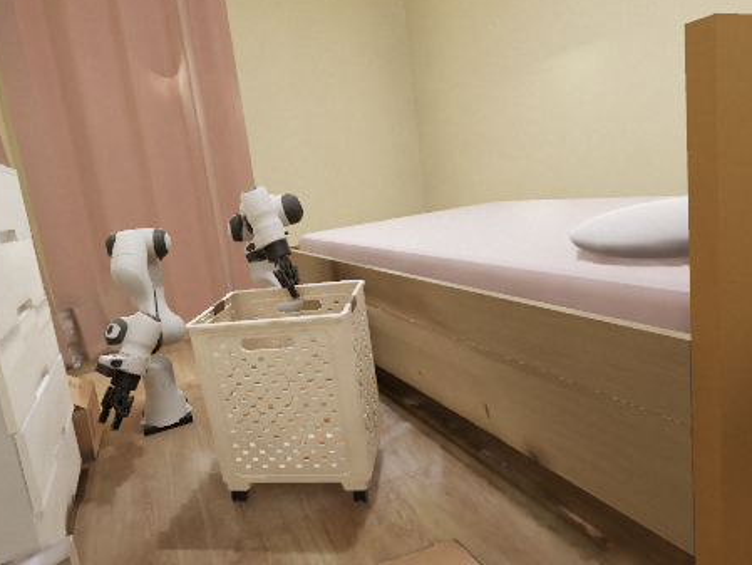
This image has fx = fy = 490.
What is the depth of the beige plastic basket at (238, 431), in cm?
131.8
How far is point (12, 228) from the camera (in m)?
1.261
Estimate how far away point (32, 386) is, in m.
1.161
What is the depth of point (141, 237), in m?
1.685
